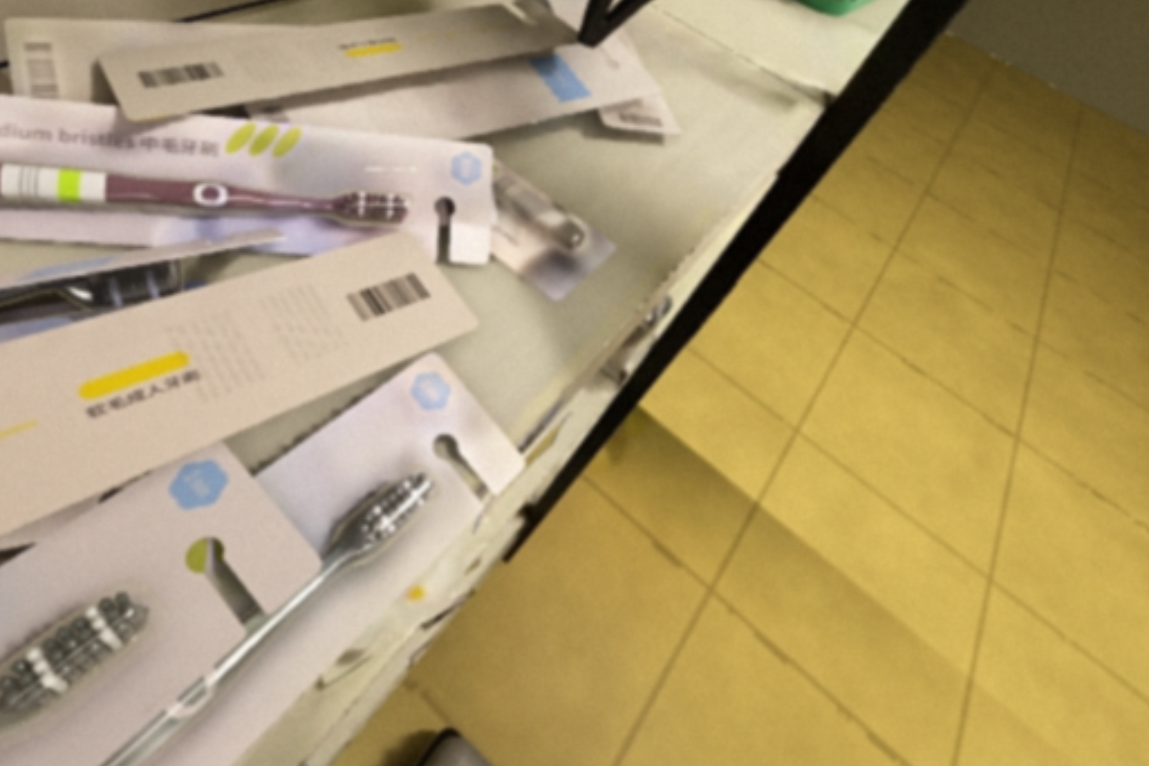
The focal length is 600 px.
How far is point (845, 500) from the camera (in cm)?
167.0
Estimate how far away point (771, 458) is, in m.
1.702
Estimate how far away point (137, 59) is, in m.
0.257
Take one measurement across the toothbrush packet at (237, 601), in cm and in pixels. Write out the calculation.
Actual size ≈ 4.9 cm
Opposite edges: (188, 552), (315, 678)
Size in the image = sqrt((315 - 188)^2 + (678 - 552)^2) = 179 px
